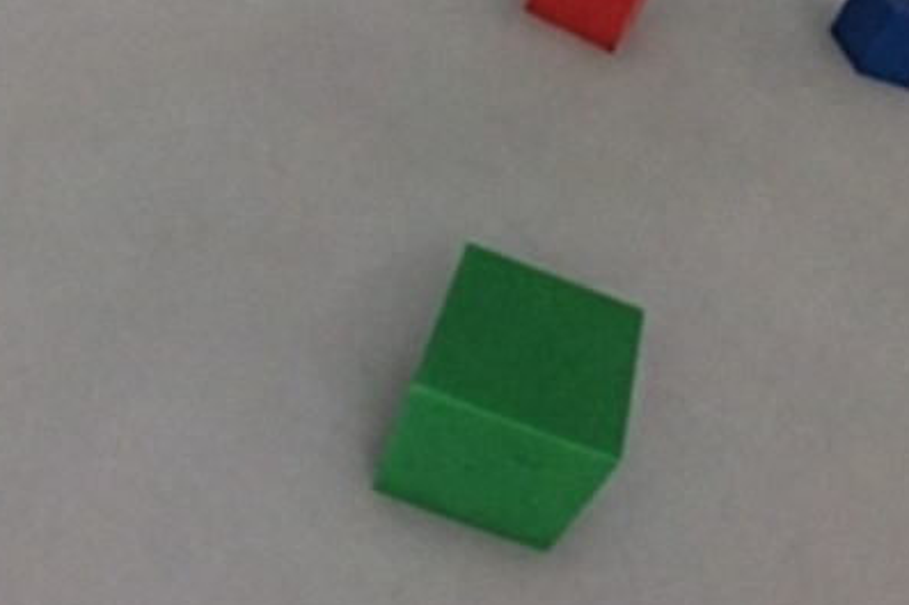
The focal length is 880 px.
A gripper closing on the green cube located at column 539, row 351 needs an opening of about 0.050 m.
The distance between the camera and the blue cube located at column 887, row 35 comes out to 0.485 m.
